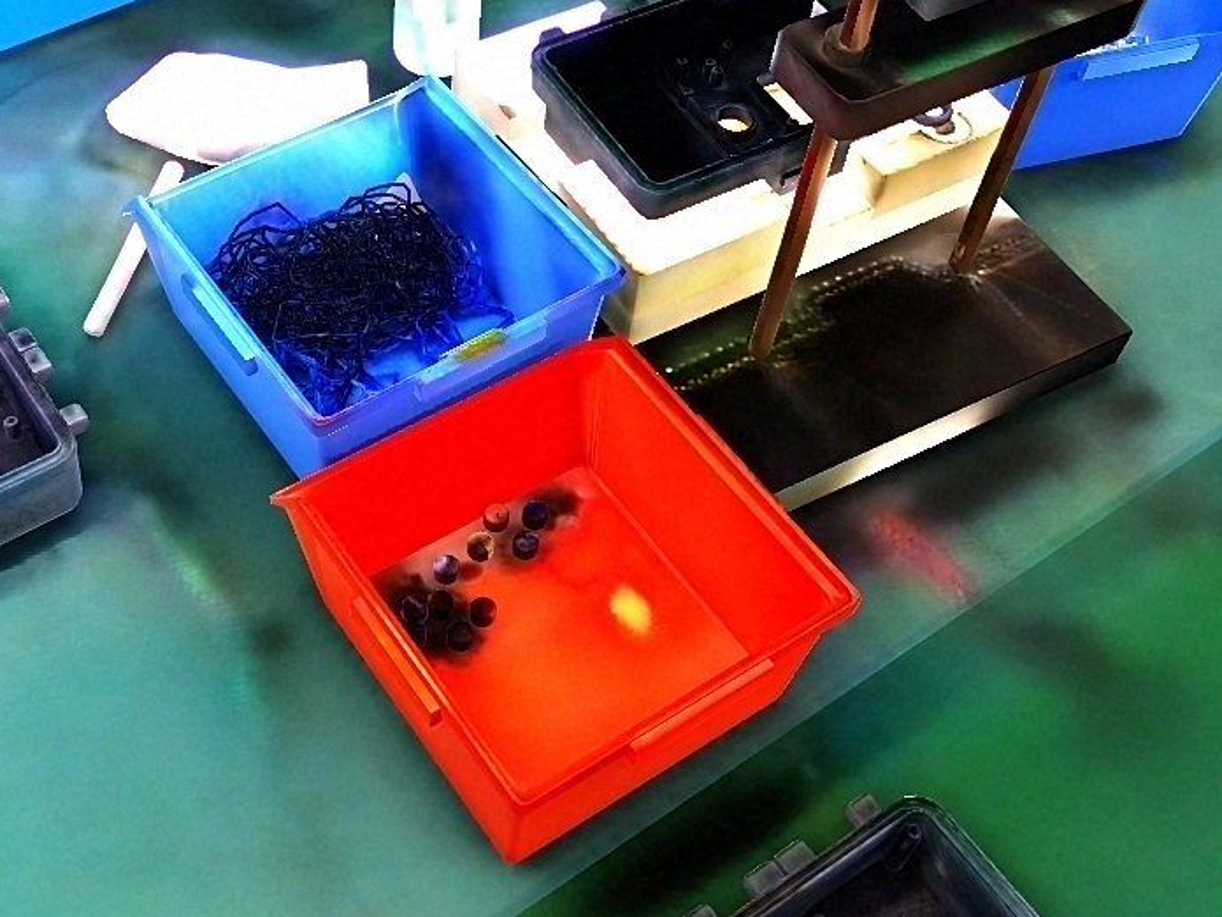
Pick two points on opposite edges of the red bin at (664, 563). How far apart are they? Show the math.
Physical size ≈ 13.4 cm
Edges: (383, 686), (742, 460)
Size in pixels = √((742 - 383)² + (686 - 460)²) = 424 px
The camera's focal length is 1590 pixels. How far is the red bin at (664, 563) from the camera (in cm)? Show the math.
Depth = focal length × physical size / size in pixels = 1590 × 13.4 / 424 = 50.2 cm
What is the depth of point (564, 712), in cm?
51.9
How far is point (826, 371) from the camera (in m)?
0.587
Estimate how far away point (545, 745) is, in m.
0.512
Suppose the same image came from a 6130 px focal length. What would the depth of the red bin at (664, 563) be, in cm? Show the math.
Depth = focal length × physical size / size in pixels = 6130 × 13.4 / 424 = 193.7 cm
